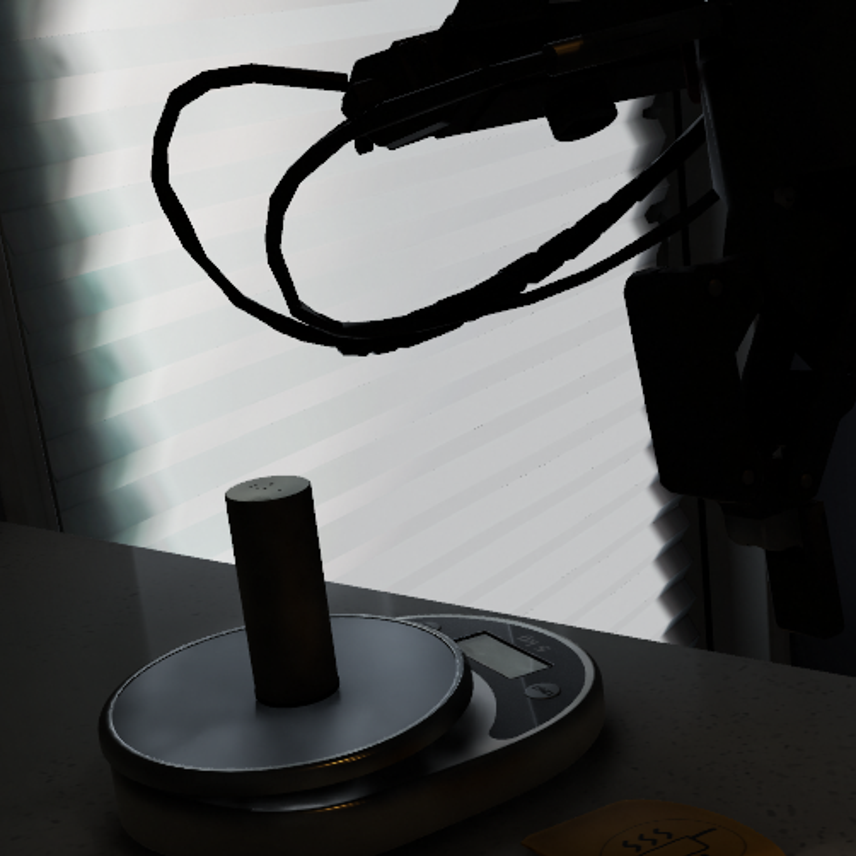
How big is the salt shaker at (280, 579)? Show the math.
True size ≈ 8.7 cm
Opposite edges: (266, 476), (299, 707)
Apparent size = √((299 - 266)² + (707 - 476)²) = 233 px
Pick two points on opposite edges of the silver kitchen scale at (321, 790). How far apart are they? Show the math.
True size ≈ 19.0 cm
Opposite edges: (112, 779), (603, 689)
Apparent size = √((603 - 112)² + (779 - 689)²) = 499 px
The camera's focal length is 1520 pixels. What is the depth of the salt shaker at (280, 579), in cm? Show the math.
Distance from the camera = focal length × true size / apparent size = 1520 × 8.7 / 233 = 56.8 cm
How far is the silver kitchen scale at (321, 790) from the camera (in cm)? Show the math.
Distance from the camera = focal length × true size / apparent size = 1520 × 19.0 / 499 = 57.9 cm
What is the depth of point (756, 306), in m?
0.372
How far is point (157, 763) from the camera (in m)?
0.536
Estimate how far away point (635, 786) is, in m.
0.572
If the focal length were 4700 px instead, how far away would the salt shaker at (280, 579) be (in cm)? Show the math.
Distance from the camera = focal length × true size / apparent size = 4700 × 8.7 / 233 = 175.5 cm
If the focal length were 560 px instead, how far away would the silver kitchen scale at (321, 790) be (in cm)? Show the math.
Distance from the camera = focal length × true size / apparent size = 560 × 19.0 / 499 = 21.3 cm
